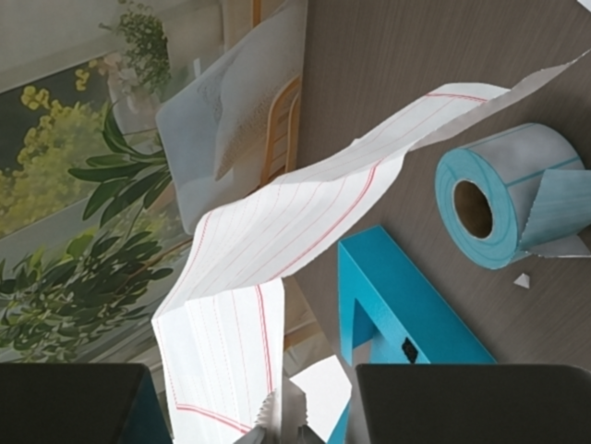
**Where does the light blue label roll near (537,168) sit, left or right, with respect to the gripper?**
right

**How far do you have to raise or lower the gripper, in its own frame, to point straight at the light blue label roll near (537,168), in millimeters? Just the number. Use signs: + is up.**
-34

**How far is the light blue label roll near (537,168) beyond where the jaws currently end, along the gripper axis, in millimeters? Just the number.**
232

